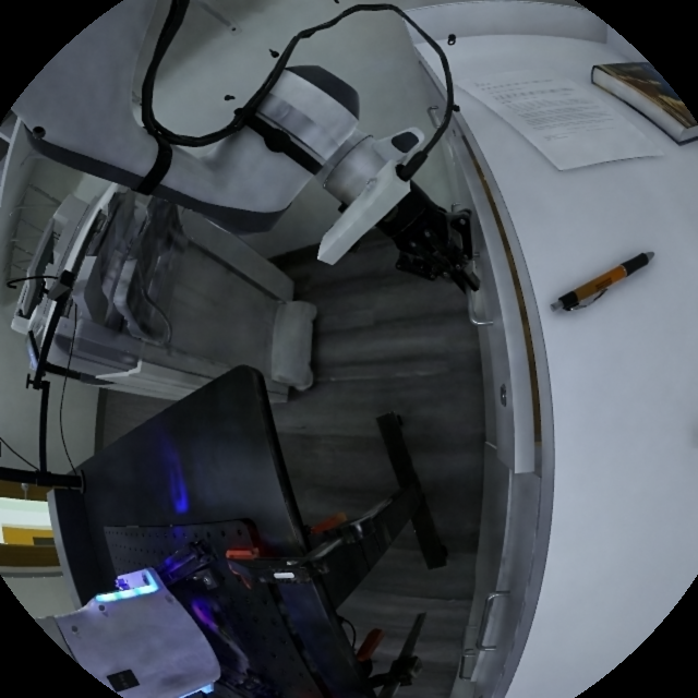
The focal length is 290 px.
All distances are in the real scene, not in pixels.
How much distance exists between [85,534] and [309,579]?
2.348 ft

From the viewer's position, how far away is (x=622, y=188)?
171mm

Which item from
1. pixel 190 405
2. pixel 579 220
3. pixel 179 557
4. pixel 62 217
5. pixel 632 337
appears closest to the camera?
pixel 632 337

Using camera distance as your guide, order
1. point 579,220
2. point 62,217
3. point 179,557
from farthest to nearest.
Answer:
point 62,217
point 179,557
point 579,220

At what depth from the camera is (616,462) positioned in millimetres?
134

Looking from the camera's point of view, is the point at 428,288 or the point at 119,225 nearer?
the point at 119,225

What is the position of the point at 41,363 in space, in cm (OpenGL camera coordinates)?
(-69.8, -3.3, -38.0)

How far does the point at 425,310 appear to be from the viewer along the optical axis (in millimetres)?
1133

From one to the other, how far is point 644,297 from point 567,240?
0.09 m

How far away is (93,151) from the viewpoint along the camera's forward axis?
82 mm

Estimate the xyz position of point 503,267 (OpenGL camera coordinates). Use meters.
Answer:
(0.158, 0.083, -0.256)

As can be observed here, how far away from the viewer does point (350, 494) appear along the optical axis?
3.422 ft

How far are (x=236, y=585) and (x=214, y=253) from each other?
92.8cm

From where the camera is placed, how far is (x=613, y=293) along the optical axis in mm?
164

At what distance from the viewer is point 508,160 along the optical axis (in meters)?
0.23

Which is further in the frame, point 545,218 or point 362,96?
point 362,96

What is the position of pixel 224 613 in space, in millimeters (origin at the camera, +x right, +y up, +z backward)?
(-139, -295, -200)

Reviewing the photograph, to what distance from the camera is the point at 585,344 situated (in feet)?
0.55

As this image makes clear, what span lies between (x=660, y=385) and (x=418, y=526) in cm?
91.1

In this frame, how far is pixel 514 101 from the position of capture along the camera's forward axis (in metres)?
0.25

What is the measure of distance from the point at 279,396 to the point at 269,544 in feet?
3.10

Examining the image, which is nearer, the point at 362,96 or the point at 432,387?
the point at 362,96

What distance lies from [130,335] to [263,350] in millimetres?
574
